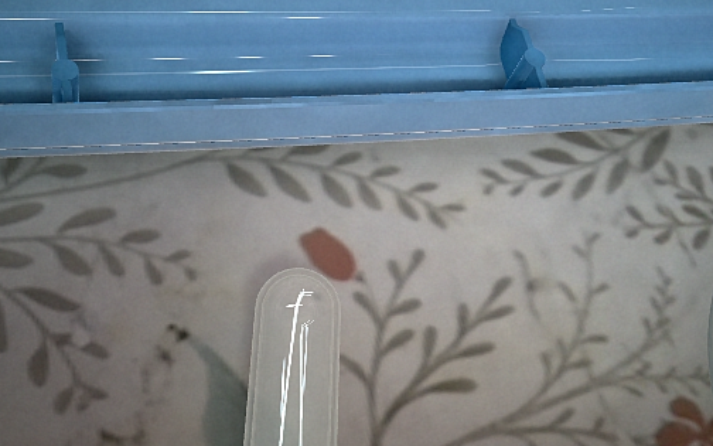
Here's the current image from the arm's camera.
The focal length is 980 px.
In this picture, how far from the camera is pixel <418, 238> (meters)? 0.155 m
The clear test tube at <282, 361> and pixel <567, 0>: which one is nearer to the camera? the clear test tube at <282, 361>
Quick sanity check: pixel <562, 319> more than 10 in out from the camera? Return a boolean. false
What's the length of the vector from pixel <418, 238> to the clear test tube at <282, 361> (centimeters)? 3.7 cm
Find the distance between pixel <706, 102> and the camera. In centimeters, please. 16.2 cm
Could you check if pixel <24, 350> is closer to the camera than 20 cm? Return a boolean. true
